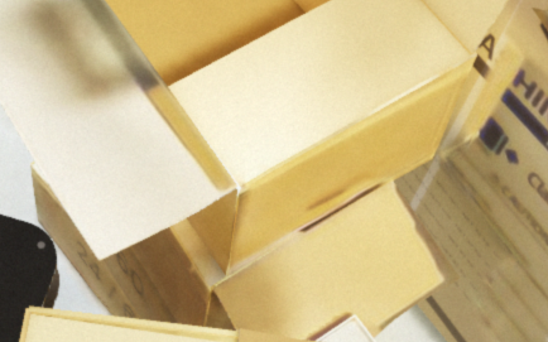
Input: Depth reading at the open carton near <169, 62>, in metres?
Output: 1.55 meters.
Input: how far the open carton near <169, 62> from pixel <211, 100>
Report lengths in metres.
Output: 0.32 meters.
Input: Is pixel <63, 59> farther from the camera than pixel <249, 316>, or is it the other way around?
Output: Pixel <249, 316>.
